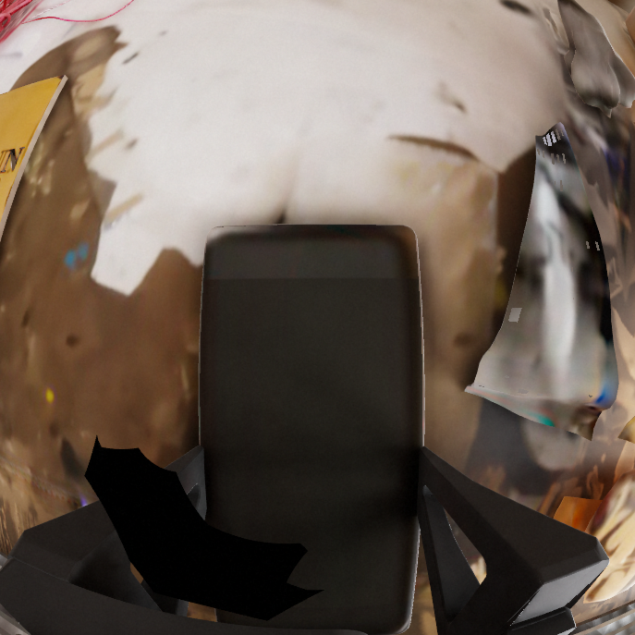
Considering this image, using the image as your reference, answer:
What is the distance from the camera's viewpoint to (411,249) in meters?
0.12

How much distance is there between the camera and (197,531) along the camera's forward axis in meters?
0.01

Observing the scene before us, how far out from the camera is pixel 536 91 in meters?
0.15

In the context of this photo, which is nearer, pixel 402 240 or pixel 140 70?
pixel 402 240

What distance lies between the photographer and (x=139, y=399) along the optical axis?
5.20 inches

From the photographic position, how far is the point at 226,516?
0.361 feet

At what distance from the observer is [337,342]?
11.9cm

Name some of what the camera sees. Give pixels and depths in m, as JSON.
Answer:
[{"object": "crumpled scrap", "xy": [607, 69], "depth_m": 0.116}]

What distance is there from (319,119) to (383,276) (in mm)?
82

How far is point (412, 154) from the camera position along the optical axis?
0.14 meters

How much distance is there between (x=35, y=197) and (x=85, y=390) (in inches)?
4.38

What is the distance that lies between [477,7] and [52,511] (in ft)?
1.28

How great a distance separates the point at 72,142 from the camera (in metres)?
0.15

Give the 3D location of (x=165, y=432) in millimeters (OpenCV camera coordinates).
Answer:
(-62, 47, 130)

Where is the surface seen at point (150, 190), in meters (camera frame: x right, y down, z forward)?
(-0.076, -0.057, 0.142)

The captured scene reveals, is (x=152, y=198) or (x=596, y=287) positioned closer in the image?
(x=596, y=287)

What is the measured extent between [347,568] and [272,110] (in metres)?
0.20

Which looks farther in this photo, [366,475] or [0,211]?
[0,211]
